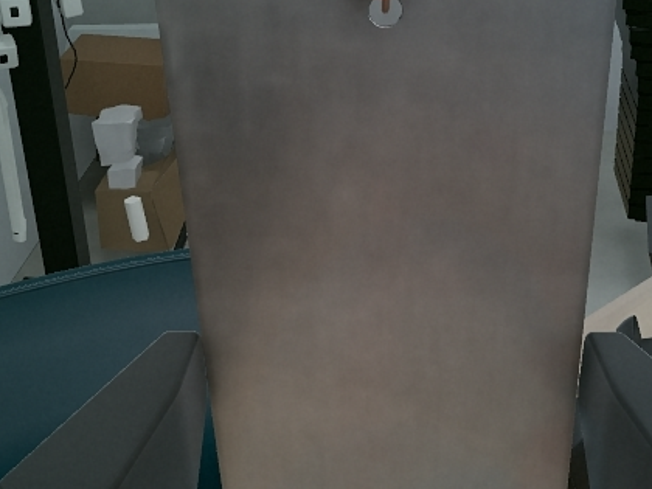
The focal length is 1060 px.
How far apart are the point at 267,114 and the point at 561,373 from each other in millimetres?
47

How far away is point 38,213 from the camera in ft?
5.668

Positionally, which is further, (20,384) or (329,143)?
(20,384)

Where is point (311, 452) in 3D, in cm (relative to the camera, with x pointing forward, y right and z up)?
(13.1, -0.2, -2.6)

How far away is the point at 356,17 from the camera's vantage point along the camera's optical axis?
101 mm

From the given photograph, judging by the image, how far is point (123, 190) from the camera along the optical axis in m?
2.007

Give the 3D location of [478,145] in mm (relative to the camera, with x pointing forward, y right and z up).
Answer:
(108, 16, 10)

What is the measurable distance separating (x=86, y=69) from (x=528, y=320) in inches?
78.11

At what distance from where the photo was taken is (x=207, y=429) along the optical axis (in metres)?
0.550

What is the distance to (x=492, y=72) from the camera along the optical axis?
0.340 ft

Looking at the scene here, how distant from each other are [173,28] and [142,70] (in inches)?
76.95

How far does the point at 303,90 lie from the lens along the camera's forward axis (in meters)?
0.106

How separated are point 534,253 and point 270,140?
1.23 inches

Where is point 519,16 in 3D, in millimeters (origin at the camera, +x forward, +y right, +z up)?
(100, 18, 22)

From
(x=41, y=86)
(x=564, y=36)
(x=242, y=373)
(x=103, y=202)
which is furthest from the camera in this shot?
(x=103, y=202)

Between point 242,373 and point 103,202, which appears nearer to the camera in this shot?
point 242,373

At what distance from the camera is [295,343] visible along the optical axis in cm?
12.2

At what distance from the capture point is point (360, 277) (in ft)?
0.384

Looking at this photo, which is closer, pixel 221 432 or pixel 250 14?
pixel 250 14

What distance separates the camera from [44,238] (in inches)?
68.92

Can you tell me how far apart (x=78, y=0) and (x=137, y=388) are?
1678mm

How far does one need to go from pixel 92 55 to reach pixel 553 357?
2.001 meters

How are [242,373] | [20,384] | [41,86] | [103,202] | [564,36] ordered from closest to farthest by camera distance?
[564,36]
[242,373]
[20,384]
[41,86]
[103,202]
